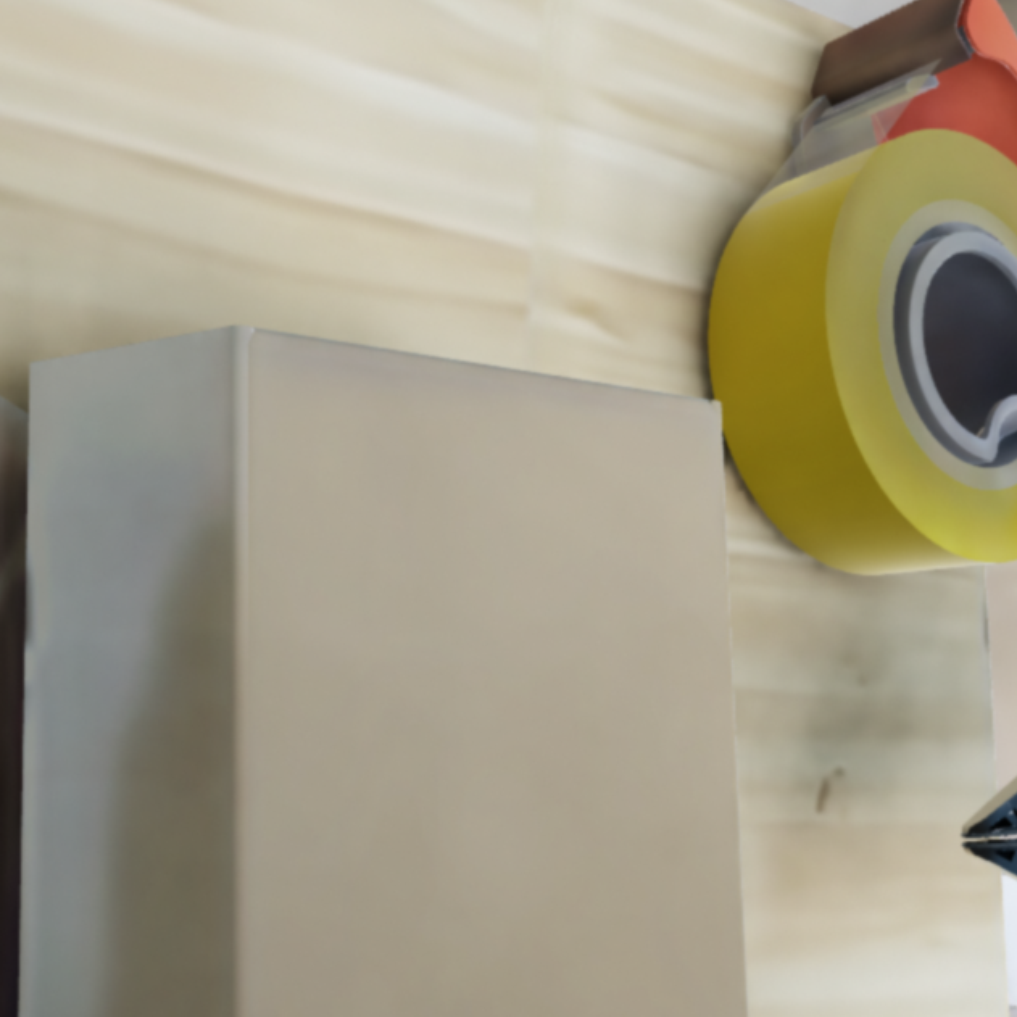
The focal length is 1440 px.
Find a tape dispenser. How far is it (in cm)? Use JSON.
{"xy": [895, 286], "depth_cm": 42.0}
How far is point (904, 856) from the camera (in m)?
0.469
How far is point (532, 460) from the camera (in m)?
0.276
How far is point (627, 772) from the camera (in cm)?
27.9
